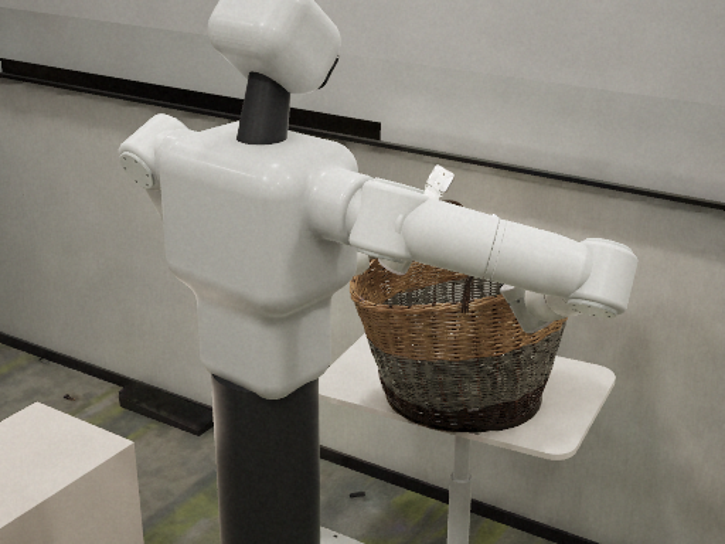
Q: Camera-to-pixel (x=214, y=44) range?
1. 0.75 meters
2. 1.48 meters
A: 2
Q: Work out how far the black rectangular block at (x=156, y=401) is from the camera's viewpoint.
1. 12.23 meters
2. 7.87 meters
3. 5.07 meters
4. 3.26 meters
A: 4
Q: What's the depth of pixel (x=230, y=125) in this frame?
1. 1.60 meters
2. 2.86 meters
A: 1
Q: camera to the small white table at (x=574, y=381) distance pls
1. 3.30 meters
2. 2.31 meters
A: 2
